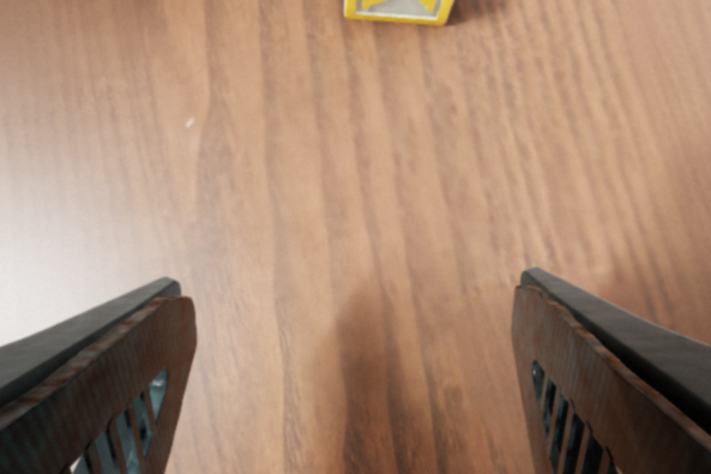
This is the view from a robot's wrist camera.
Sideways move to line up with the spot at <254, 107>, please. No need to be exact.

3 cm left

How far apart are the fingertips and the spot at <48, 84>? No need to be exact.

approx. 11 cm

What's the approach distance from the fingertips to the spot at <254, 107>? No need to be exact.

approx. 8 cm

